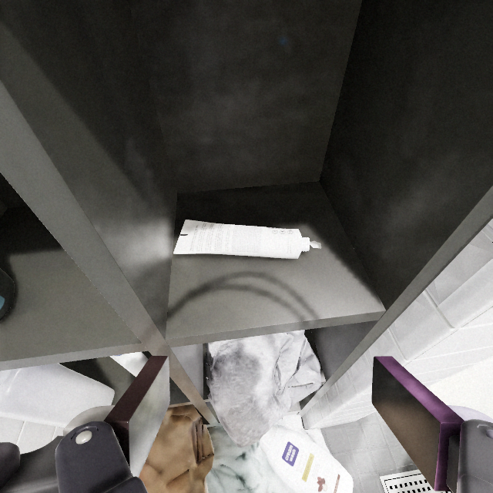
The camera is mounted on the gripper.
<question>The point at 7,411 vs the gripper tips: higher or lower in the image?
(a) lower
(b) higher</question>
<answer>(a)</answer>
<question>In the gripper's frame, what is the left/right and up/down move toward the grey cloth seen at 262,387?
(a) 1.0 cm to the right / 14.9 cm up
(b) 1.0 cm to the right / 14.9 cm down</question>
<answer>(b)</answer>
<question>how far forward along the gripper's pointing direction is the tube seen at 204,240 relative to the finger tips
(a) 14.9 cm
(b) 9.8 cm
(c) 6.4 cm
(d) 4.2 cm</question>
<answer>(a)</answer>
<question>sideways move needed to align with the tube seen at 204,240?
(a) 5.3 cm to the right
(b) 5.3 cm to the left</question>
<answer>(b)</answer>
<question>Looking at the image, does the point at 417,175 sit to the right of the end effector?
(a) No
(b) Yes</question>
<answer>(b)</answer>
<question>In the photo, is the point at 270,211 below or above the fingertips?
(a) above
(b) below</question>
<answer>(a)</answer>
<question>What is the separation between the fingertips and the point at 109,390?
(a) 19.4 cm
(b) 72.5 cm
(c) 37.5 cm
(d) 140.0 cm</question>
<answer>(c)</answer>
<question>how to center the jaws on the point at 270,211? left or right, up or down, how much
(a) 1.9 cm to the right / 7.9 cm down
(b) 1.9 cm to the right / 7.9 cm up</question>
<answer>(b)</answer>
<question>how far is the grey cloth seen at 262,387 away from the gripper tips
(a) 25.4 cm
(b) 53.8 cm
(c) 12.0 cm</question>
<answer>(a)</answer>
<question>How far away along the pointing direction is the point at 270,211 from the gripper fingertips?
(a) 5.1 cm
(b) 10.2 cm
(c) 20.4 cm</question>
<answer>(c)</answer>
